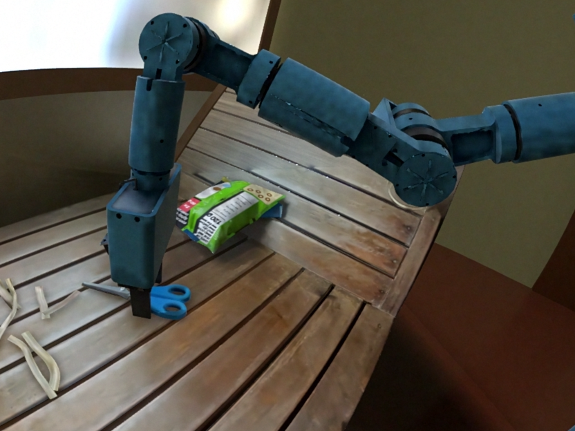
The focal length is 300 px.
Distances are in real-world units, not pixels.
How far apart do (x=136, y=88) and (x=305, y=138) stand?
170mm

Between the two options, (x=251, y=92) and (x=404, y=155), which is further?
(x=404, y=155)

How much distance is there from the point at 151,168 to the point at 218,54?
131 millimetres

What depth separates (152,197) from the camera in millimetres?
268

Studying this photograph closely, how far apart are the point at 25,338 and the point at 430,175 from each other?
48.9cm

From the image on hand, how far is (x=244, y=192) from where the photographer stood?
54.6 centimetres

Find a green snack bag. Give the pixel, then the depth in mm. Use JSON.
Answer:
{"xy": [216, 208], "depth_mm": 510}

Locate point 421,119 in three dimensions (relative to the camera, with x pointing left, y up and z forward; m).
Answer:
(-0.163, 0.115, 0.330)

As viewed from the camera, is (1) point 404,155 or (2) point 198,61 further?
(1) point 404,155

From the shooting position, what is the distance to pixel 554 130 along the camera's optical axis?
25.4 cm

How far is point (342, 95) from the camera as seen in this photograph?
10.45 inches

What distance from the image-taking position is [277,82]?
25.4cm

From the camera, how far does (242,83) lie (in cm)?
25.9

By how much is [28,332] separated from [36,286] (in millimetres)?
85

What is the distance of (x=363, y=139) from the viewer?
0.290 meters

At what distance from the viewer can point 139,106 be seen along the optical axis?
0.238 metres

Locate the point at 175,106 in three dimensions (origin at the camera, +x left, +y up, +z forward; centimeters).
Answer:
(10.2, 9.9, 25.1)

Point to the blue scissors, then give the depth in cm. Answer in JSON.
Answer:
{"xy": [165, 298], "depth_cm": 37.1}
